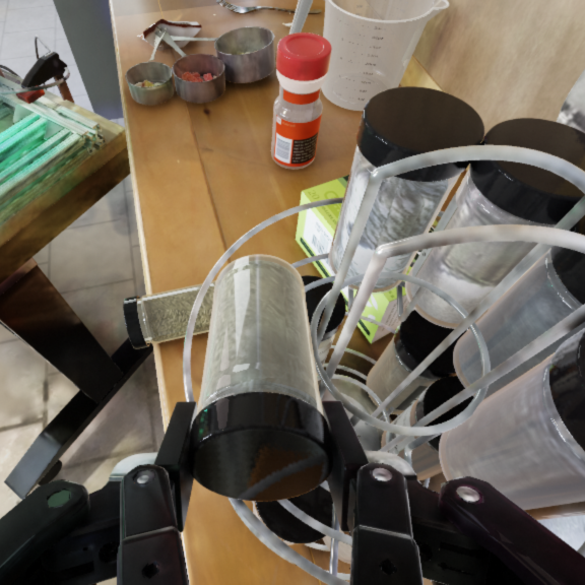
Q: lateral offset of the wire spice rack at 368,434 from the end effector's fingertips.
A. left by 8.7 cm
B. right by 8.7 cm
B.
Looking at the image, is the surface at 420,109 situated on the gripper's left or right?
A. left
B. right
B.
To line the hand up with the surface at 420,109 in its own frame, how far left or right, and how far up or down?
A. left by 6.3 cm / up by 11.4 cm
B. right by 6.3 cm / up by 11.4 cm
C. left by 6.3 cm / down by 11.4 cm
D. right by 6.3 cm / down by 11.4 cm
B.
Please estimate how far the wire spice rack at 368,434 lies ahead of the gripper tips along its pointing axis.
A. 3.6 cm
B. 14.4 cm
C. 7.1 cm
B.
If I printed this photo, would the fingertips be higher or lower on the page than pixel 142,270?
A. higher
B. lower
B.
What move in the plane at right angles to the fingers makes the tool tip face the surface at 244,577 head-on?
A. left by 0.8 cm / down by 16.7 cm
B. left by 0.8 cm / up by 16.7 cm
A.
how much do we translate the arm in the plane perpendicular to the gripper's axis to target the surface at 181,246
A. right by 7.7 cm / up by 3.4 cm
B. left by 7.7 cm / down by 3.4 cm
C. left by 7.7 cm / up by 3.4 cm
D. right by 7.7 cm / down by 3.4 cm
C.
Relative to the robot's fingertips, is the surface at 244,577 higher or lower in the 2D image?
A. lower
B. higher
A.
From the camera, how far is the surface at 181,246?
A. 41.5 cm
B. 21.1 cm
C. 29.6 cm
A.
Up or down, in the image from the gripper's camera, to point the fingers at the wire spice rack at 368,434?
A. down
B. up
A.
